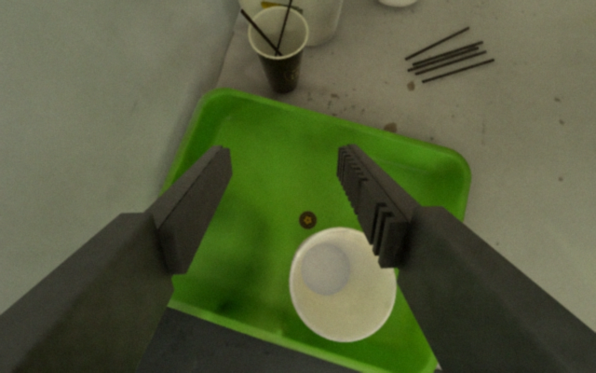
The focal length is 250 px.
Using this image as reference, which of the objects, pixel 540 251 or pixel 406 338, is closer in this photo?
pixel 406 338

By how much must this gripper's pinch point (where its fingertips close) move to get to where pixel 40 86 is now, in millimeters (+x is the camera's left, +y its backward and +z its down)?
(166, -66, -56)

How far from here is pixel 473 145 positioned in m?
0.370

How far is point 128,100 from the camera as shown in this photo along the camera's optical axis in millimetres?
241

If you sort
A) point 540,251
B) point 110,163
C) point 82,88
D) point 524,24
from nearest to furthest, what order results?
1. point 82,88
2. point 110,163
3. point 540,251
4. point 524,24

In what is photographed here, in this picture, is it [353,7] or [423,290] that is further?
[353,7]

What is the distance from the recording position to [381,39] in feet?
1.335

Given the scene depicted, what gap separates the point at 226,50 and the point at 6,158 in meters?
0.324

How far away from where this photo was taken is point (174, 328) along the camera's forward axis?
1.061 feet

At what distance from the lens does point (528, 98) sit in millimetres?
385

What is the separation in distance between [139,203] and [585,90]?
65.6 cm

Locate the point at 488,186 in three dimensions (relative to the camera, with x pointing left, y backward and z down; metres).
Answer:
(-0.272, -0.358, -0.001)

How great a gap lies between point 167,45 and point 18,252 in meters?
0.229

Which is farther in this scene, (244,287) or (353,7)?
(353,7)

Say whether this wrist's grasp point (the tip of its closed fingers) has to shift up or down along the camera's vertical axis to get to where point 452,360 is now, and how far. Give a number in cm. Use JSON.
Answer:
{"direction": "down", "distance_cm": 3.6}

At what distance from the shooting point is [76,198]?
212 mm

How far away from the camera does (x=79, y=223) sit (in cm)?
22.1

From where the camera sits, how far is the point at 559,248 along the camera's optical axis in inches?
13.41

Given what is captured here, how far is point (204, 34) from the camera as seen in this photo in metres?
0.340

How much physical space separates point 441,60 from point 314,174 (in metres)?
0.276

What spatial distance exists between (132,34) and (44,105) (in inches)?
4.03

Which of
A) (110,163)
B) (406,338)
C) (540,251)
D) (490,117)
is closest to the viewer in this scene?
(110,163)

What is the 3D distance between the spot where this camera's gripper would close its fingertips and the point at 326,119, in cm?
24.9

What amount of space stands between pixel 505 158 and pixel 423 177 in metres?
0.128

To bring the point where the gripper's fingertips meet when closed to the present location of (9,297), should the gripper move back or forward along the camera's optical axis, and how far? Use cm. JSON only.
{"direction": "forward", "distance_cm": 8.0}

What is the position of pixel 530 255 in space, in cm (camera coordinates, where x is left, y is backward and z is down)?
(-31.4, -33.9, 9.2)

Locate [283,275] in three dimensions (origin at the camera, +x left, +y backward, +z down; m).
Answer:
(0.019, -0.331, 0.117)
